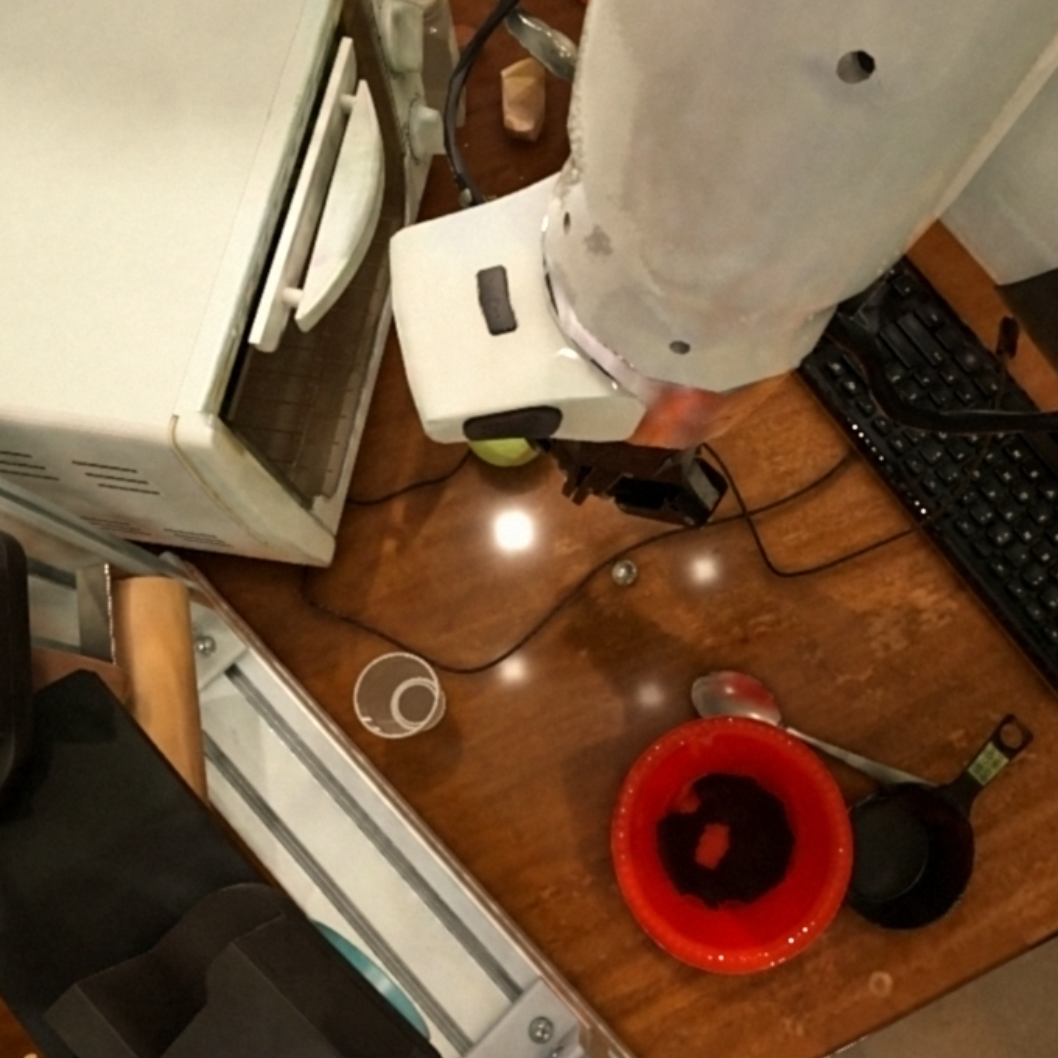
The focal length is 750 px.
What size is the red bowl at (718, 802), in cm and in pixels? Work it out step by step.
Physical size: about 14.8 cm
Edges: (674, 729), (788, 958)
Size in pixels = sqrt((788 - 674)^2 + (958 - 729)^2) = 256 px
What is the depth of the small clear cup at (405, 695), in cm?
46.0
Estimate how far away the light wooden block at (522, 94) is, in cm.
62.8
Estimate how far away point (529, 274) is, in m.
0.222
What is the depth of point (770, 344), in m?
0.198
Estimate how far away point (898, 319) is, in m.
0.588
